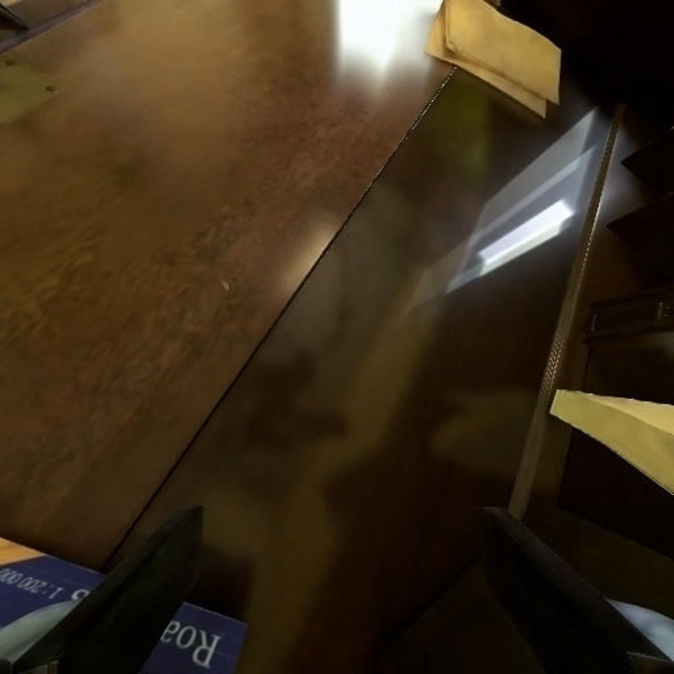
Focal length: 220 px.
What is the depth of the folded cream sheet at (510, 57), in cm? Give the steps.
True size ≈ 17.8 cm
Edges: (435, 17), (559, 83)
Size in the image = √((559 - 435)² + (83 - 17)²) = 140 px
Distance = focal length × true size / size in the image = 220 × 17.8 / 140 = 28.0 cm
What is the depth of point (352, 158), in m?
0.20
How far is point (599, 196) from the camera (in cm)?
26.6
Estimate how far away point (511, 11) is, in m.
0.31
